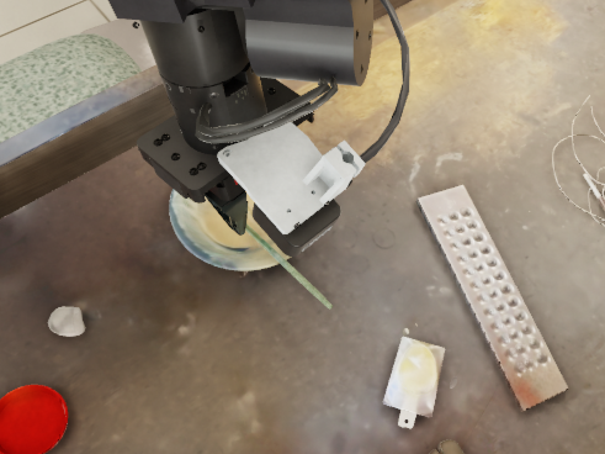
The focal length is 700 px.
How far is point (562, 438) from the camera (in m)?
0.56
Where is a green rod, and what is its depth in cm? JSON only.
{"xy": [281, 260], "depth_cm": 55.6}
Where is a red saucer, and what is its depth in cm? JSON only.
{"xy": [30, 417], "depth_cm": 49.7}
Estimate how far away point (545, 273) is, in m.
0.62
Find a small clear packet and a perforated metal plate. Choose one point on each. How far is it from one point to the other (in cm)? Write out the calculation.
Small clear packet: at (425, 365), depth ≈ 55.3 cm
Perforated metal plate: at (493, 300), depth ≈ 59.5 cm
Difference in the image plane ≈ 7.6 cm
Depth difference = 59.5 - 55.3 = 4.2 cm
Straight-line distance = √(difference in the image plane² + depth difference²) = √(7.6² + 4.2²) = 8.7 cm
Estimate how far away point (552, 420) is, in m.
0.56
